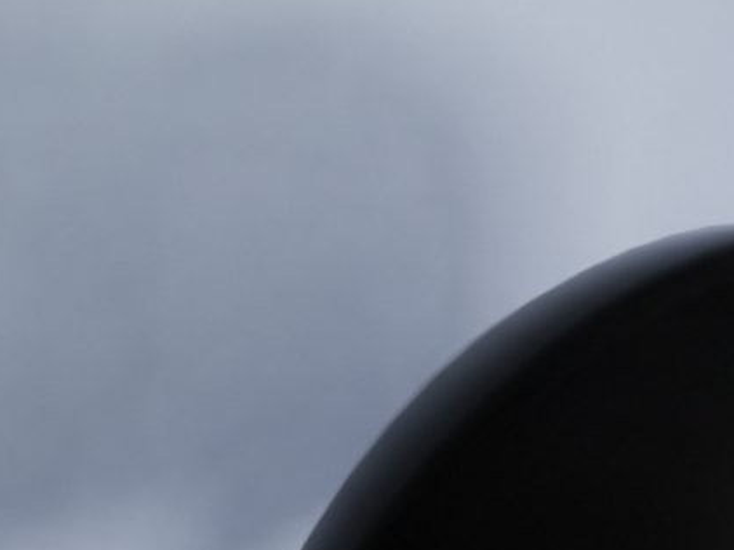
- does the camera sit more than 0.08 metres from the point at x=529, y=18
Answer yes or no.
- Yes
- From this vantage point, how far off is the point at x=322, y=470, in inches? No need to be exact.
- Roughly 7 inches.
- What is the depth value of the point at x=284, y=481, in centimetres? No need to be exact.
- Its depth is about 17 centimetres.
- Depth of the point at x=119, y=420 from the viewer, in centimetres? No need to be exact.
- 15 centimetres from the camera.
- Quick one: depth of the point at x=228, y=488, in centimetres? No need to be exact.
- Maybe 16 centimetres.
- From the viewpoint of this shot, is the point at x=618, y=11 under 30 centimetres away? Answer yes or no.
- Yes
